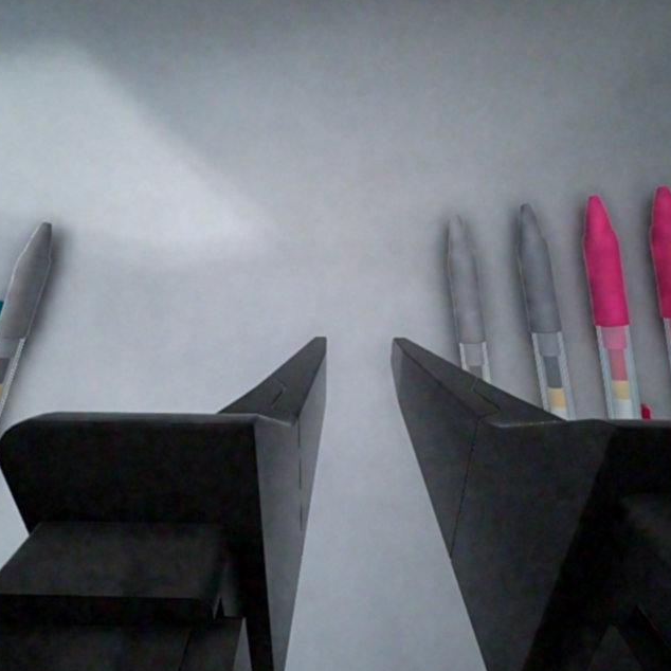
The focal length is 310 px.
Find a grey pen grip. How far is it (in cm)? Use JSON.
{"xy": [544, 297], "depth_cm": 13.3}
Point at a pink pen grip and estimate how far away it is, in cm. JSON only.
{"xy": [669, 280], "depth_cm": 13.4}
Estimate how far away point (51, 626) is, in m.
0.03
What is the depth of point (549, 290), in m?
0.13
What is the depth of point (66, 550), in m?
0.03
